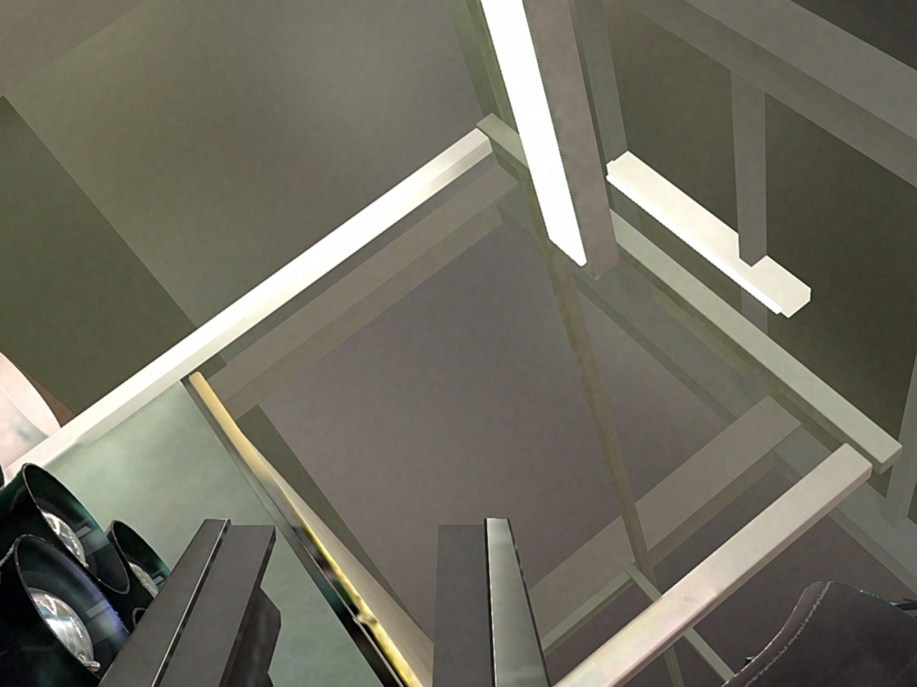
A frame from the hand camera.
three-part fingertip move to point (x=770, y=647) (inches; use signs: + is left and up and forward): -4.0, -2.9, +3.5
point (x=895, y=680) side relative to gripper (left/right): right
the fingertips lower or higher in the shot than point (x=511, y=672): higher
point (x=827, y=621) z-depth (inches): 10.5
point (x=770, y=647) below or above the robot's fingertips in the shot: below
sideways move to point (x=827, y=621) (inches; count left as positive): -4.4
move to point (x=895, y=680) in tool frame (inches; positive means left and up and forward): -4.6, -2.2, +1.9
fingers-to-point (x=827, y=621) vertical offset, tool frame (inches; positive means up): -2.3
